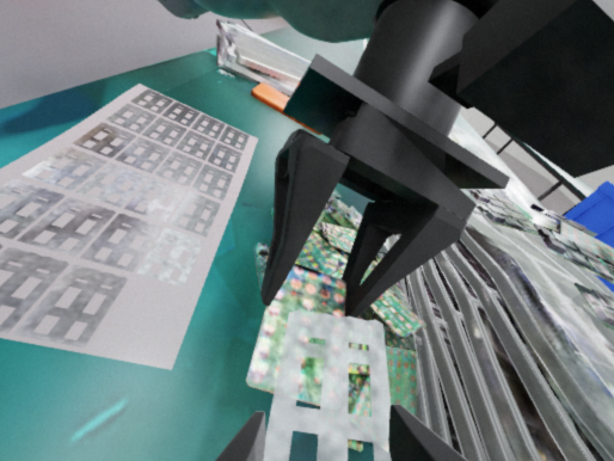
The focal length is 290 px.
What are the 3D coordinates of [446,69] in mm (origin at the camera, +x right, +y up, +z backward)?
(47, 55, -97)

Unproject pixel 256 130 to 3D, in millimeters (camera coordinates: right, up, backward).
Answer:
(-89, 174, -503)

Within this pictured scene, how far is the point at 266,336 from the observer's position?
130 mm

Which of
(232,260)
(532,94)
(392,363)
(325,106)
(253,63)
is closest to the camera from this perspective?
(532,94)

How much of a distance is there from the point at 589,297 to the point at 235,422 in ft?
0.897

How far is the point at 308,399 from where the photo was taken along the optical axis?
0.119 m

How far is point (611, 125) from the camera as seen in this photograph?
0.061 m

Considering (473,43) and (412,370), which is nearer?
(473,43)

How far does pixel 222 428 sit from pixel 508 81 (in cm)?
23.6

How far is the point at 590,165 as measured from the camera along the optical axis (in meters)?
0.071

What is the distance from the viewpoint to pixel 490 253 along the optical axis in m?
0.283

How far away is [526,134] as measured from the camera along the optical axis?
69mm

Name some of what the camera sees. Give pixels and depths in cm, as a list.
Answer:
- stacked tray [569,395]: 17.6 cm

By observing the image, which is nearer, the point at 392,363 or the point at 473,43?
the point at 473,43

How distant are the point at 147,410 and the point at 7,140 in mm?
271

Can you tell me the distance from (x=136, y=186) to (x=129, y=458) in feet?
0.736

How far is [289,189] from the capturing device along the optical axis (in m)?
0.118

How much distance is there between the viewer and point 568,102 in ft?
0.194
